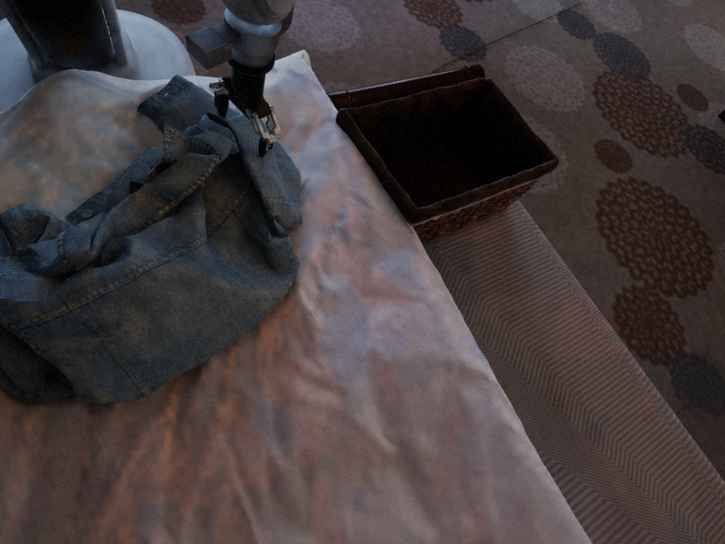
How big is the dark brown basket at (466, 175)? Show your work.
Real size ≈ 35.5 cm
Edges: (414, 94), (497, 212)
Size in pixels = √((497 - 414)² + (212 - 94)²) = 144 px
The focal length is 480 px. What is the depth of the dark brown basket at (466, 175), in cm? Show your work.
Distance = focal length × real size / size in pixels = 480 × 35.5 / 144 = 118.3 cm
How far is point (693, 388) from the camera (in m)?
1.725
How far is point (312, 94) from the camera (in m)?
1.032
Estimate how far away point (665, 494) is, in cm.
102.1
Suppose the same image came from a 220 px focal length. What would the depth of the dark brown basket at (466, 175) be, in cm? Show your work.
Distance = focal length × real size / size in pixels = 220 × 35.5 / 144 = 54.2 cm
